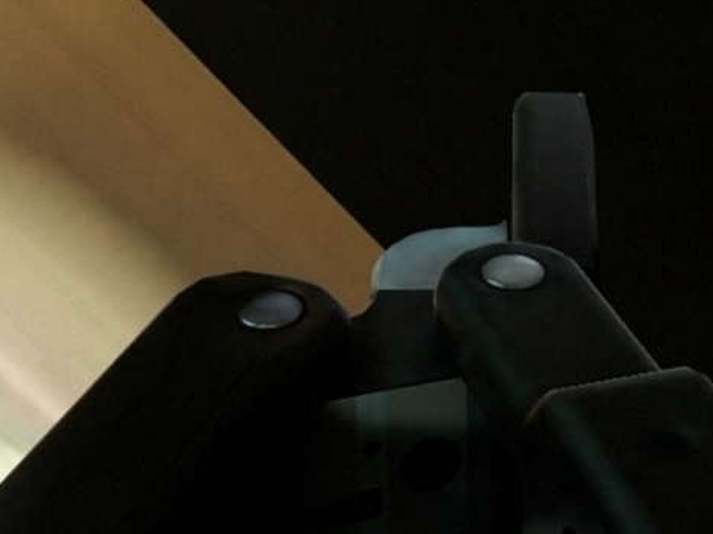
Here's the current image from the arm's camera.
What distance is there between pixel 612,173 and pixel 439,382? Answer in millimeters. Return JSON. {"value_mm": 137}
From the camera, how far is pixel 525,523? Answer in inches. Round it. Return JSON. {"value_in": 4}
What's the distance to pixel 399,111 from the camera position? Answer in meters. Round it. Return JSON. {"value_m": 0.25}
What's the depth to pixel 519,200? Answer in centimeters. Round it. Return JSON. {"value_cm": 14}
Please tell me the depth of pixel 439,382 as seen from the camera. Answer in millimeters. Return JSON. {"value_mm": 117}
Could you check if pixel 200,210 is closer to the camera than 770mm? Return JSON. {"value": false}
